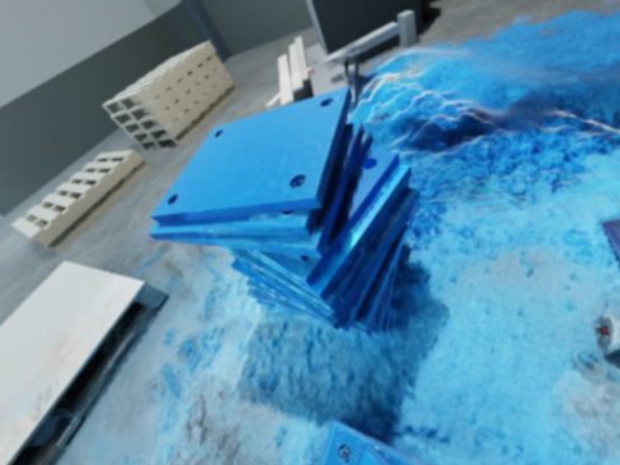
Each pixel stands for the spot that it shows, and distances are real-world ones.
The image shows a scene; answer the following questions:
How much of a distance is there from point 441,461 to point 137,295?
4.685 feet

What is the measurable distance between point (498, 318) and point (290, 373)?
72.6 centimetres

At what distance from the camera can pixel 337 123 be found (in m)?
0.57

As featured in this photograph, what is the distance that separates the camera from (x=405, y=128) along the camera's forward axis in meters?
1.37

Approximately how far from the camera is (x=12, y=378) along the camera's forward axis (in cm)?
130.5

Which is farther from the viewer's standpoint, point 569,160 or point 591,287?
point 569,160

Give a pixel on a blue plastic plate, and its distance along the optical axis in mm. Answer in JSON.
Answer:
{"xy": [299, 144], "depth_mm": 585}

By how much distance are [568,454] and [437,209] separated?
791 millimetres

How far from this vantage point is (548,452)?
52.9 centimetres

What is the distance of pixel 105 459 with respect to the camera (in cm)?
101.4

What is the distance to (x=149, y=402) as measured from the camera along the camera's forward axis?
108.8 cm

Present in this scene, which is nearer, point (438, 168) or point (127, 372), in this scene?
point (438, 168)

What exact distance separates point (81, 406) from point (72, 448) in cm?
15.2

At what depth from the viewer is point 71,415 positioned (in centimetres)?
115.0

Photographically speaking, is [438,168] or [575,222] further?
[438,168]

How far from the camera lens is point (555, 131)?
0.95 metres

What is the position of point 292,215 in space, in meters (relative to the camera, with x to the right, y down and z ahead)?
(-0.030, -0.033, 0.494)

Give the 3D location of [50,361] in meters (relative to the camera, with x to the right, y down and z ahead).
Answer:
(-1.224, 0.616, 1.261)
